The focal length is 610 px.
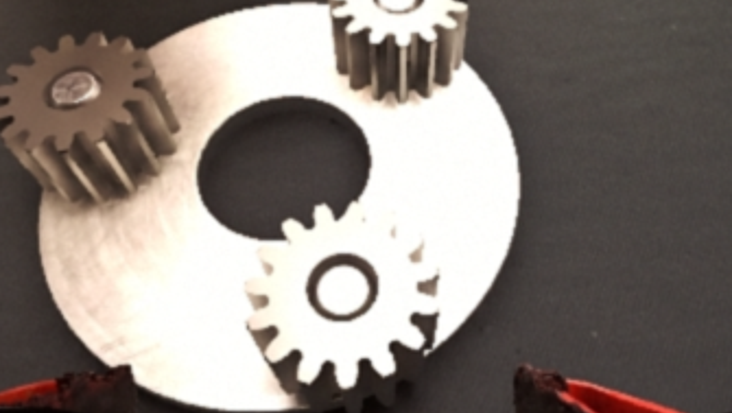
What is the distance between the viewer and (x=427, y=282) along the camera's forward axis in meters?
0.135

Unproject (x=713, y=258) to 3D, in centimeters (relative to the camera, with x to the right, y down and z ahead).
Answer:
(9.8, 1.4, 16.9)

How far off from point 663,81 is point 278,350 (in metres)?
0.157

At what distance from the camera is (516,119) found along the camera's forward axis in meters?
0.196

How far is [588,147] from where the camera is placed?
189mm

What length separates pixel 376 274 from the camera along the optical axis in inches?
5.31

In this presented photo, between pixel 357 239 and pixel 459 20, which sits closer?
pixel 357 239

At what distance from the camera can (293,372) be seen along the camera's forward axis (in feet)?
0.452

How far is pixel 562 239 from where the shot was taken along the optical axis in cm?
17.4

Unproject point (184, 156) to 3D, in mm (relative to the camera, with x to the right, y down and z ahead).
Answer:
(-53, -16, 184)

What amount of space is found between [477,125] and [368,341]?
3.33 inches

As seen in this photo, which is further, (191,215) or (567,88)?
(567,88)

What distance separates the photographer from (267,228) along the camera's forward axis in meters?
0.180

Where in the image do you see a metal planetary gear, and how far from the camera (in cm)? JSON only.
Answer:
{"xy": [355, 348], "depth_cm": 12.7}

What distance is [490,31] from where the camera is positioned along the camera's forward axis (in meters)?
0.216

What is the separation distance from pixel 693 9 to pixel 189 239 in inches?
7.68

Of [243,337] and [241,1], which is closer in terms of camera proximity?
[243,337]

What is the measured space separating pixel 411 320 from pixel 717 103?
0.448 ft
